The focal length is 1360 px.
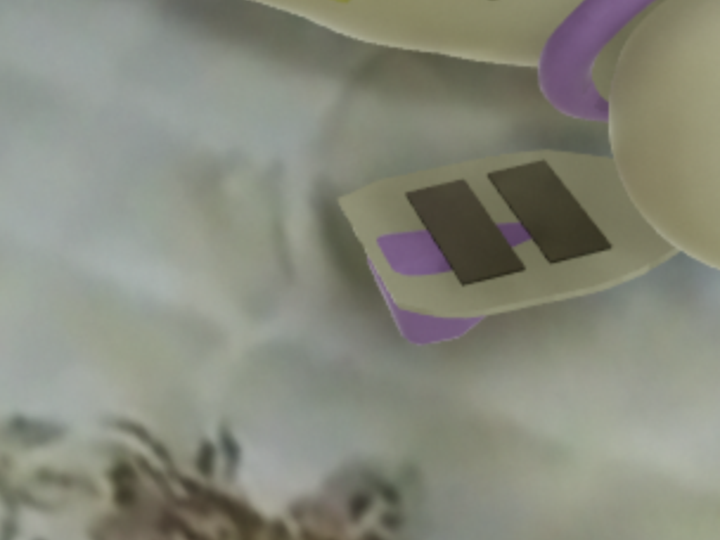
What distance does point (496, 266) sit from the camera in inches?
8.11

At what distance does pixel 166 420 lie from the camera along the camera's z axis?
0.22 metres

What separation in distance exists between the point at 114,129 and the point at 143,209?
0.01 meters

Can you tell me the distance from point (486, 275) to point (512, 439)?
0.04 meters

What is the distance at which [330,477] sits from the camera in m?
0.22

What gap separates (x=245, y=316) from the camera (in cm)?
22.5

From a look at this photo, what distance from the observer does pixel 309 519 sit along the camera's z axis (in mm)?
221

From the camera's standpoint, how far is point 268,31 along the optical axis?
232mm

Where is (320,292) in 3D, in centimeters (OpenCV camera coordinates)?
(-0.7, 0.4, 22.6)

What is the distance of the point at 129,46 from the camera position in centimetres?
23.0

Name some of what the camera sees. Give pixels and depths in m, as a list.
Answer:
- battery cover (453, 238): 0.211 m

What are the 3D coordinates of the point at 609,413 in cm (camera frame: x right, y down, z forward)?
(4.1, 2.4, 22.8)

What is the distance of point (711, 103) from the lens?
154mm

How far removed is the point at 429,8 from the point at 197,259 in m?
0.08
